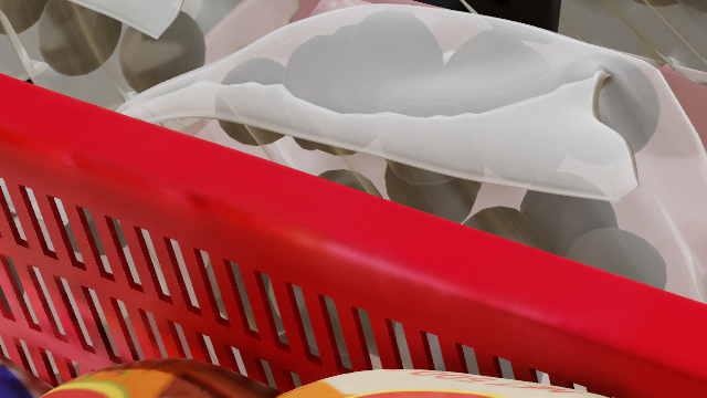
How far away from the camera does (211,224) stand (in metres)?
0.541

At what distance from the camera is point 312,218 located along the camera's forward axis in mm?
526

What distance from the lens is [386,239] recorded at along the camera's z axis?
0.516 meters

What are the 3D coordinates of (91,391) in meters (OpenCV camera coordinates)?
(-0.054, 0.040, 0.563)

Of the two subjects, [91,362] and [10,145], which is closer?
[10,145]

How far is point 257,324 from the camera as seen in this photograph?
55.3cm

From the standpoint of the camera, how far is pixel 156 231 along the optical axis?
556 millimetres

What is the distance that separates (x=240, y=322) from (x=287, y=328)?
0.048 feet

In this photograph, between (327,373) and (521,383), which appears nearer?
(521,383)

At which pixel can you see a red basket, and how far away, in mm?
(363, 232), 519 mm

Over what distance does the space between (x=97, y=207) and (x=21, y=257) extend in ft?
0.141

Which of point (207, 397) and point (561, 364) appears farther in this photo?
point (207, 397)

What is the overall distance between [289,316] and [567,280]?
7.1cm

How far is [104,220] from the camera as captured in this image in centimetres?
56.7

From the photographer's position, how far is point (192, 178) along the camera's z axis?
54.4cm

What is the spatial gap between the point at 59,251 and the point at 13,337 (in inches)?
2.14

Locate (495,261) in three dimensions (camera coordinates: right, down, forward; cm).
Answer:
(2.6, 1.2, 50.4)

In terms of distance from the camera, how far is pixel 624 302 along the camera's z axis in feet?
1.599
